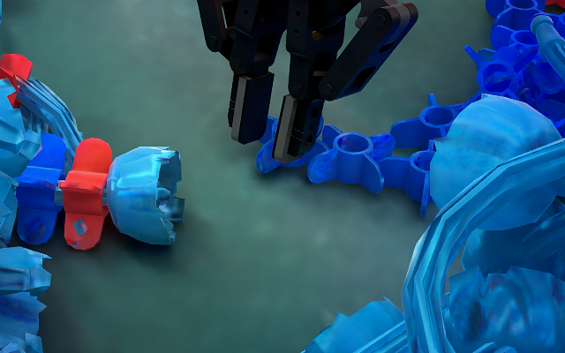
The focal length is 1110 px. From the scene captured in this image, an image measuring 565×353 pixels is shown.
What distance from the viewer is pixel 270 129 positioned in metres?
0.623

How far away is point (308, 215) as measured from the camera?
581 mm

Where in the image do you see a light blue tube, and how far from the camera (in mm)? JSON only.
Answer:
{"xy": [545, 32], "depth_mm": 609}

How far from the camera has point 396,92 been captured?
2.248ft

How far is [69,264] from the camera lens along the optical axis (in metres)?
0.543

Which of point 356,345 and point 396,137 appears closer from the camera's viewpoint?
point 356,345

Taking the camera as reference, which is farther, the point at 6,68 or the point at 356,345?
the point at 6,68

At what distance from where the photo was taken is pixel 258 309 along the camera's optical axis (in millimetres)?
522

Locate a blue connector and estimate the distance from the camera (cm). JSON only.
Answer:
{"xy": [358, 163], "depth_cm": 59.7}

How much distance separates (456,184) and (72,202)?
242mm

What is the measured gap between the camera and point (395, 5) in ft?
1.724

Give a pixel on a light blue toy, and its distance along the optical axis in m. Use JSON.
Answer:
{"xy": [137, 201], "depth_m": 0.529}

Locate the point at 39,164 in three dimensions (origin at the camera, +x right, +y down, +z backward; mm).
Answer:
(-123, -6, -558)

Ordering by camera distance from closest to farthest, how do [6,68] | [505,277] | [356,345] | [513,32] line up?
1. [505,277]
2. [356,345]
3. [6,68]
4. [513,32]

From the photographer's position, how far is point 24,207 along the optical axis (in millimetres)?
554

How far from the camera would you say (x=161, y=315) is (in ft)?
1.694

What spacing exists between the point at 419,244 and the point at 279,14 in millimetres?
250

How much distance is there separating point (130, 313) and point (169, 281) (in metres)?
0.029

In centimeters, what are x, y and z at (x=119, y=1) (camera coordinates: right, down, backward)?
(-11.3, -12.2, -77.1)

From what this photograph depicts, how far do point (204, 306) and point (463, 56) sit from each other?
0.292 m
